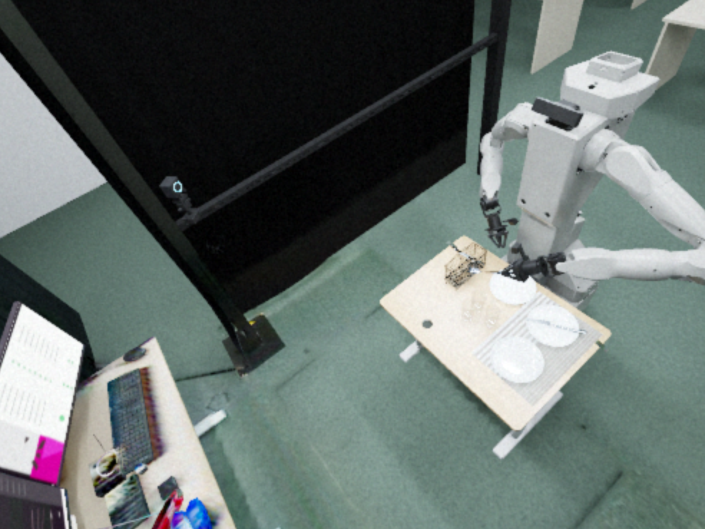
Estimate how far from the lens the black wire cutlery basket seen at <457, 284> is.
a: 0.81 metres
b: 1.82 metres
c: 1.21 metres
b
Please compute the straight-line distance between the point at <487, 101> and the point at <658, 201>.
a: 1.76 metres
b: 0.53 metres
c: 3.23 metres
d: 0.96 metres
a
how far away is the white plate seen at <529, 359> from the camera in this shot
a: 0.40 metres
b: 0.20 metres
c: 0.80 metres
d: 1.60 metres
d
